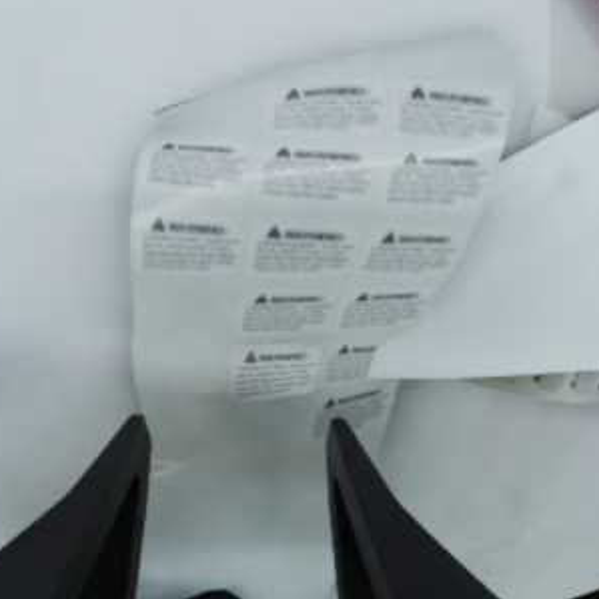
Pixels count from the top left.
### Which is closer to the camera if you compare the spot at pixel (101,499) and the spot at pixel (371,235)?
The spot at pixel (101,499) is nearer the lens.

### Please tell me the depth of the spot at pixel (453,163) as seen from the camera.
The spot at pixel (453,163) sits about 11.0 centimetres away.

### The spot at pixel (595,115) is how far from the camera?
12.6 centimetres.

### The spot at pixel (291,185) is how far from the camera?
Its depth is about 11.1 centimetres.

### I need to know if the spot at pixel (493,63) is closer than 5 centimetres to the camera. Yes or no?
no

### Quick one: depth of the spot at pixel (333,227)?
Maybe 11.9 centimetres.

